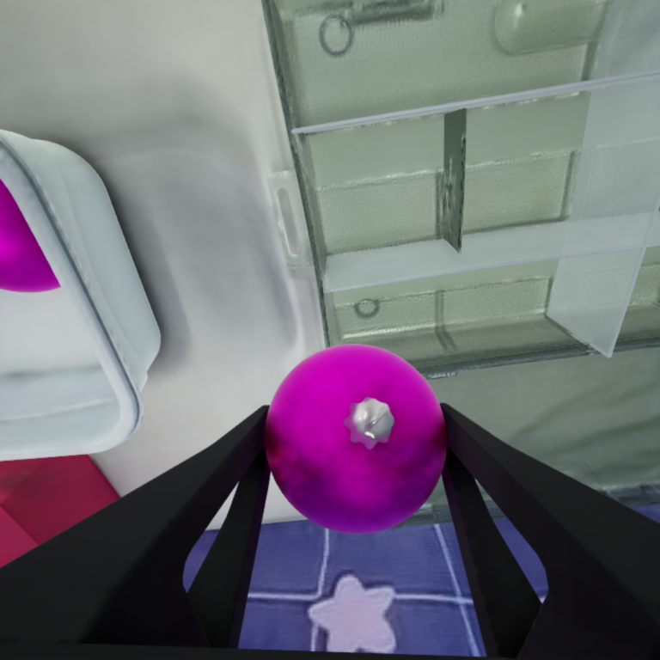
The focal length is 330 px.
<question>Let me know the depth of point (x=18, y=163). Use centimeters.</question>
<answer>11.7 cm</answer>
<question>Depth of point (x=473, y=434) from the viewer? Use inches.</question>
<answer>3.3 in</answer>
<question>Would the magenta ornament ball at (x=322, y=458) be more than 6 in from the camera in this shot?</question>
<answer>no</answer>
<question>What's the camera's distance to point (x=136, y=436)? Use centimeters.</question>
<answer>26.5 cm</answer>
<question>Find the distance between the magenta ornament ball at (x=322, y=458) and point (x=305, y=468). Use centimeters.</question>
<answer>0.6 cm</answer>
